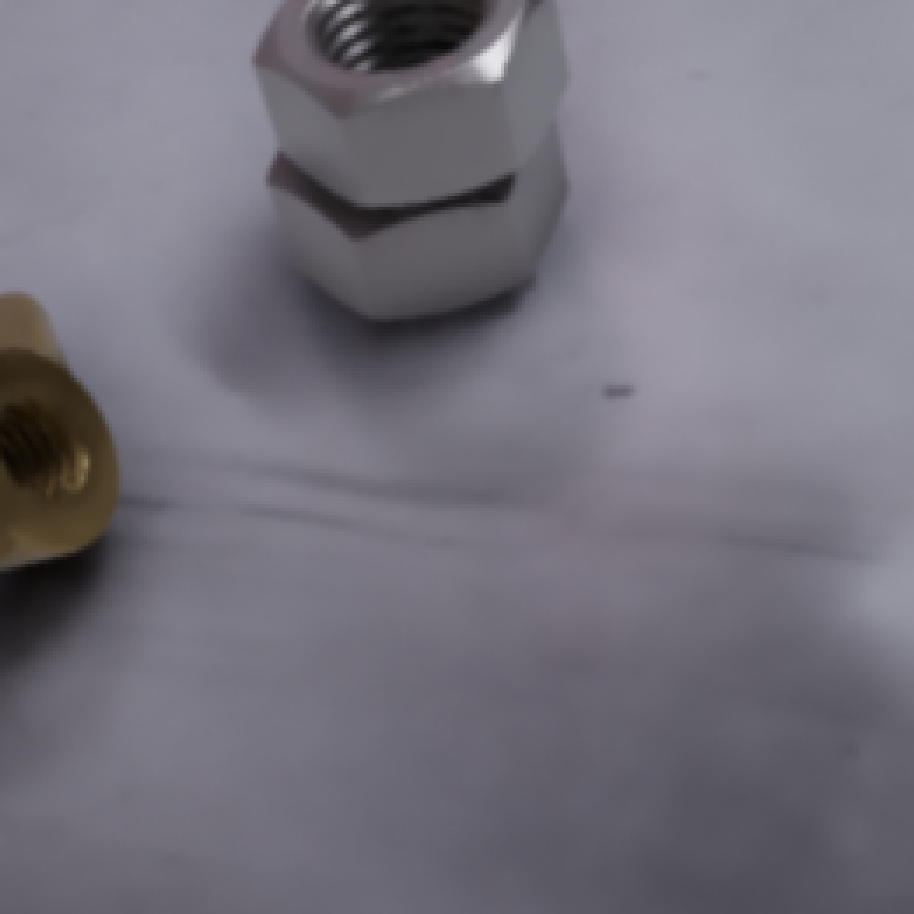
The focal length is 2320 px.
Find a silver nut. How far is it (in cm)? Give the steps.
Position in the image: (471, 89)
Edge pixels: (266, 108), (563, 33)
Span in the image = √((563 - 266)² + (108 - 33)²) = 306 px
Physical span ≈ 2.7 cm
Depth = focal length × physical span / span in the image = 2320 × 2.7 / 306 = 20.5 cm
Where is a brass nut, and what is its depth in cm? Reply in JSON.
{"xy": [15, 425], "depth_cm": 19.3}
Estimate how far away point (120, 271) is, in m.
0.22
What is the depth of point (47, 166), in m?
0.23
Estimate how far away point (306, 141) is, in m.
0.20
